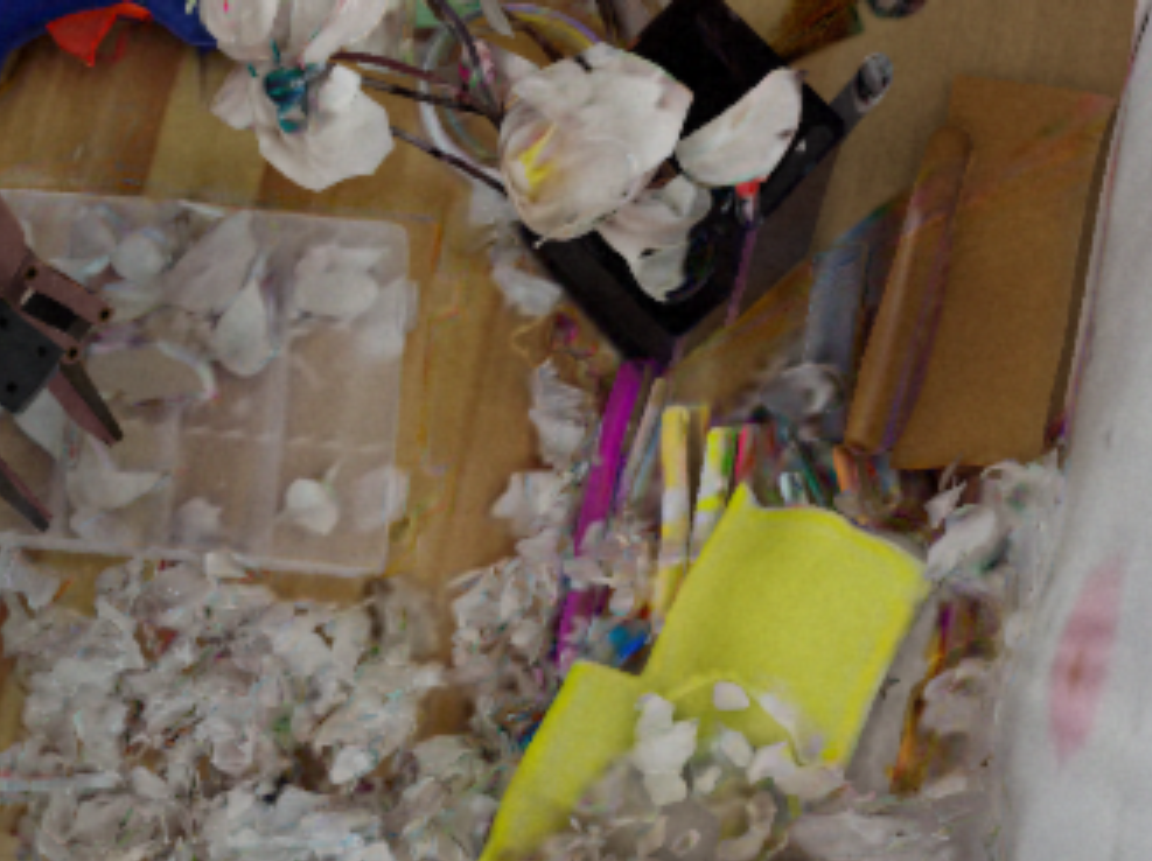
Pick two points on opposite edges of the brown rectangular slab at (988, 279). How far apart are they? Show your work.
Real size ~ 7.6 cm
Endpoints: (893, 259), (1071, 297)
Apparent size = sqrt((1071 - 893)**2 + (297 - 259)**2) = 182 px
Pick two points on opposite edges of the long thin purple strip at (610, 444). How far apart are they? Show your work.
Real size ~ 8.7 cm
Endpoints: (585, 559), (630, 361)
Apparent size = sqrt((630 - 585)**2 + (559 - 361)**2) = 203 px
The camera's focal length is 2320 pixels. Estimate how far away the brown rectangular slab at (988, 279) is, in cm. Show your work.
Distance = focal length * real size / apparent size = 2320 * 7.6 / 182 = 96.9 cm
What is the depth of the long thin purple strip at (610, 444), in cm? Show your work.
Distance = focal length * real size / apparent size = 2320 * 8.7 / 203 = 99.4 cm
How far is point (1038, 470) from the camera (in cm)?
94.4
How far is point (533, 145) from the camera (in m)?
0.83
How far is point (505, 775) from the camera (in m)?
0.92
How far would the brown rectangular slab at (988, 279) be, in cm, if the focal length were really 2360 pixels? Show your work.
Distance = focal length * real size / apparent size = 2360 * 7.6 / 182 = 98.5 cm
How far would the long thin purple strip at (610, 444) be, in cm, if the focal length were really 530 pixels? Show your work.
Distance = focal length * real size / apparent size = 530 * 8.7 / 203 = 22.7 cm
